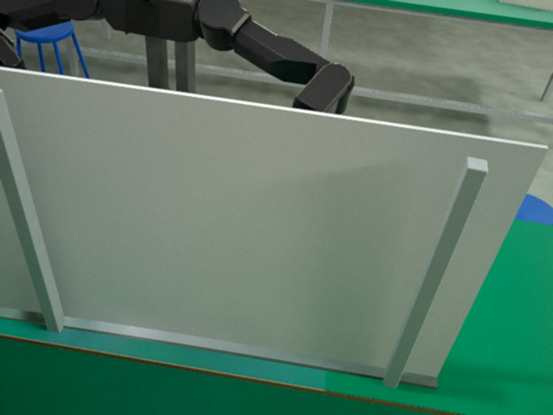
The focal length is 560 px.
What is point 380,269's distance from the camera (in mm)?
1046

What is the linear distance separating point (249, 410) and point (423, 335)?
15.40 inches

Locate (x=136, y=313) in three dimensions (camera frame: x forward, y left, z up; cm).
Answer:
(123.1, 31.1, -23.4)

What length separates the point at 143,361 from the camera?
1223 millimetres

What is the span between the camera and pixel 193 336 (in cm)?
125.4

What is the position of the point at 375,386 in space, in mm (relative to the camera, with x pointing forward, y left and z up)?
(1211, -215, -390)

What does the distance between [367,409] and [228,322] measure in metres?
0.345

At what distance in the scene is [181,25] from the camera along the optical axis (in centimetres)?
149.9

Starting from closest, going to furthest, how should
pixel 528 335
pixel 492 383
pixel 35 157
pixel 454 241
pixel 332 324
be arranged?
pixel 454 241, pixel 35 157, pixel 332 324, pixel 492 383, pixel 528 335

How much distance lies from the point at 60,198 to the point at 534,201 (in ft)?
6.121

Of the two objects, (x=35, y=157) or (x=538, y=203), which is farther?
(x=538, y=203)

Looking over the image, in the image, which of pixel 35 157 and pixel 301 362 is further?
pixel 301 362

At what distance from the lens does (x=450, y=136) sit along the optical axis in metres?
0.847

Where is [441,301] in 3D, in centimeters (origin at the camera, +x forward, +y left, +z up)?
(107.8, -31.9, -18.1)

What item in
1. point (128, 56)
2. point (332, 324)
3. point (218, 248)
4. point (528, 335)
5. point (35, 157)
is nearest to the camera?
point (35, 157)

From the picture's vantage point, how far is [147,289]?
1174 millimetres

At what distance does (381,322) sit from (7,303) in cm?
83.6

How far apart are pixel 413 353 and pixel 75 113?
825mm

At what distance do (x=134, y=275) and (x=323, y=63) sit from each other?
714 mm

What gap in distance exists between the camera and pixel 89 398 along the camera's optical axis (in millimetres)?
1137

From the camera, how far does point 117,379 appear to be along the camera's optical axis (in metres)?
1.172

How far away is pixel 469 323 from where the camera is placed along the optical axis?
4.472 ft

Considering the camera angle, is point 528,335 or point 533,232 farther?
point 533,232
